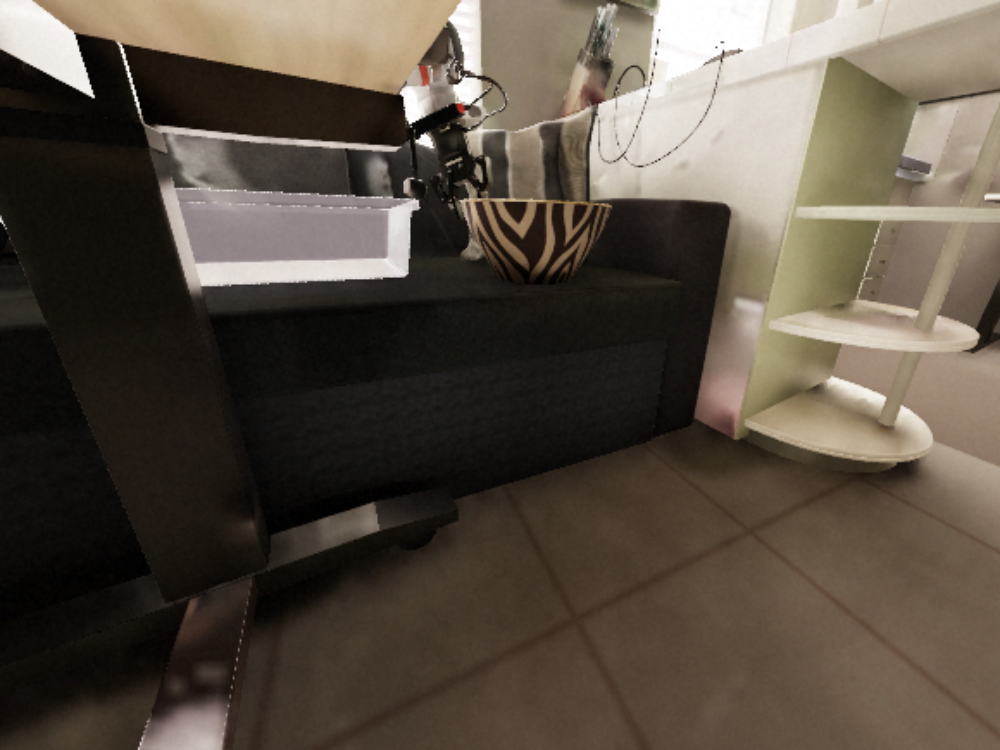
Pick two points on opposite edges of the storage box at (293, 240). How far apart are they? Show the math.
Physical size ≈ 15.7 cm
Edges: (292, 282), (296, 193)
Size in the image = sqrt((296 - 292)^2 + (282 - 193)^2) = 89 px
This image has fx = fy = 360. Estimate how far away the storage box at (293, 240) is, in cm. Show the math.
Distance from the camera = focal length * physical size / size in the image = 360 * 15.7 / 89 = 63.5 cm
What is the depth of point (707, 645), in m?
0.520
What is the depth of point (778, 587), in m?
0.608
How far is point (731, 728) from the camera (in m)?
0.436
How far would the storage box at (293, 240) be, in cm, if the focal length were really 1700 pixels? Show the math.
Distance from the camera = focal length * physical size / size in the image = 1700 * 15.7 / 89 = 299.9 cm
